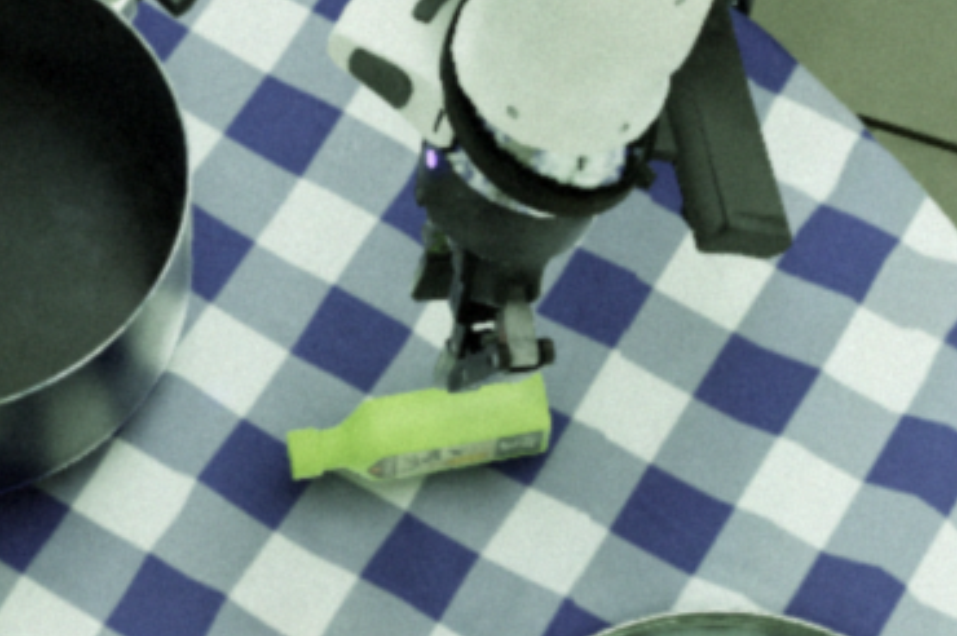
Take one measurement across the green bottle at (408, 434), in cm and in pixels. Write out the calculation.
True size ≈ 11.9 cm
Edges: (287, 454), (548, 411)
Apparent size = sqrt((548 - 287)^2 + (454 - 411)^2) = 265 px
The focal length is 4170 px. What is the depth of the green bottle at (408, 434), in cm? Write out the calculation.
Depth = focal length * true size / apparent size = 4170 * 11.9 / 265 = 187.3 cm
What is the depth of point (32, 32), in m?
1.944
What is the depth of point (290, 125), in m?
1.985
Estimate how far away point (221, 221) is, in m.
1.961
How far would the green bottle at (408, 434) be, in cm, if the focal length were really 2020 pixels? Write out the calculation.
Depth = focal length * true size / apparent size = 2020 * 11.9 / 265 = 90.7 cm
